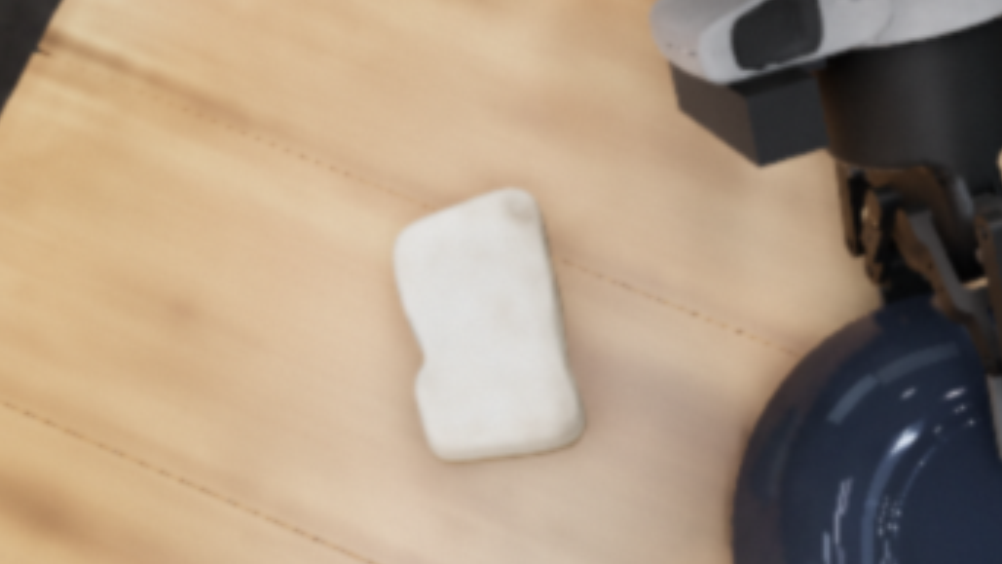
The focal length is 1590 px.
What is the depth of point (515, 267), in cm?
66.7
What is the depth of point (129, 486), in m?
0.670
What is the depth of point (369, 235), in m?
0.699
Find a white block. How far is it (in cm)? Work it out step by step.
Pixel: (495, 284)
Opposite edges: (458, 204), (511, 458)
Apparent span = √((511 - 458)² + (458 - 204)²) = 259 px
Real span ≈ 10.9 cm
Distance from the camera = focal length × real span / apparent span = 1590 × 10.9 / 259 = 66.9 cm
